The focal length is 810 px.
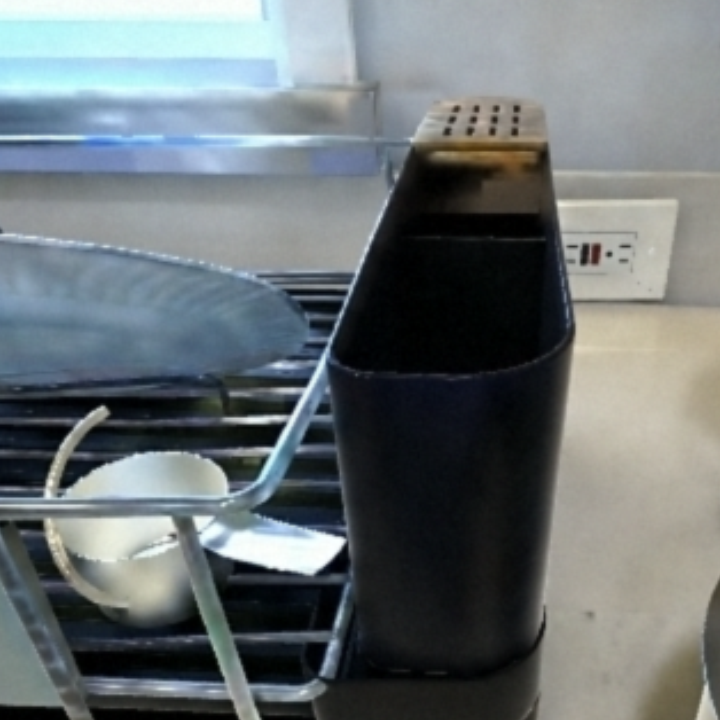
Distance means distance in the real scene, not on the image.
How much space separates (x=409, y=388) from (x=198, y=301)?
0.382 ft

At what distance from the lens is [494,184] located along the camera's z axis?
1.181 ft

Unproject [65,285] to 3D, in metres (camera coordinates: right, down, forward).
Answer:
(-0.082, -0.020, 0.248)

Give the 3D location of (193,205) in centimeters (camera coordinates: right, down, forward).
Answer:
(-12.5, -11.7, 67.2)

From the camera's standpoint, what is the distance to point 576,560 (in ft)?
1.288

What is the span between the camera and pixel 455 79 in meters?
0.604

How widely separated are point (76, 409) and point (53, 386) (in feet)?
0.230

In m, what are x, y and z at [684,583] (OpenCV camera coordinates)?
(0.159, 0.110, 0.371)

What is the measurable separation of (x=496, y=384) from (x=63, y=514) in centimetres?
10.2

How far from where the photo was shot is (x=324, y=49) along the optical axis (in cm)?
59.0

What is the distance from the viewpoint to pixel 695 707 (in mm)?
309

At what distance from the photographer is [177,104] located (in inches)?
24.13

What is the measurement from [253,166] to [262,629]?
0.417 metres

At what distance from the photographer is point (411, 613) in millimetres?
217

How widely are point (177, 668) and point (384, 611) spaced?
89 mm

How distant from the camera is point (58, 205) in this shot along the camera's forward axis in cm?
69.1

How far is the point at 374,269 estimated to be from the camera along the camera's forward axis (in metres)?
0.254

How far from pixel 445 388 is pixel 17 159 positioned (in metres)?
0.564
